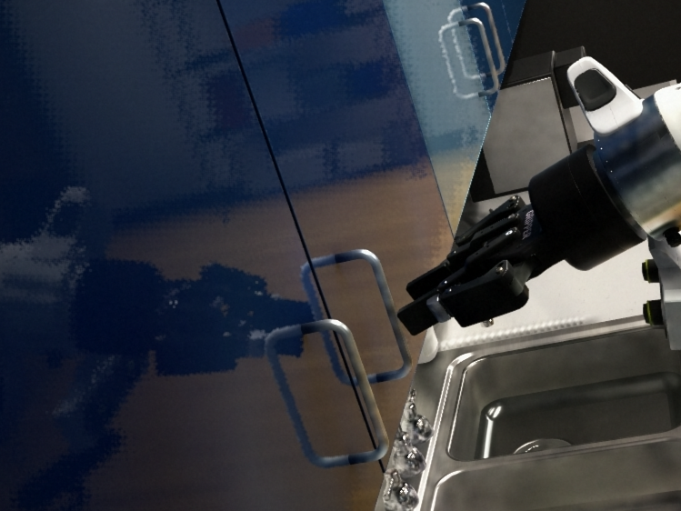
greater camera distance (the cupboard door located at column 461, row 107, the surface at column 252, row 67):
The cupboard door located at column 461, row 107.
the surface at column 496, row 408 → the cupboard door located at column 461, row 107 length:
96.5 centimeters.
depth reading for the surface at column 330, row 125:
86.7 centimeters.
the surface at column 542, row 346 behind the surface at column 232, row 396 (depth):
156.2 centimeters.
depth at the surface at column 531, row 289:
240.8 centimeters.
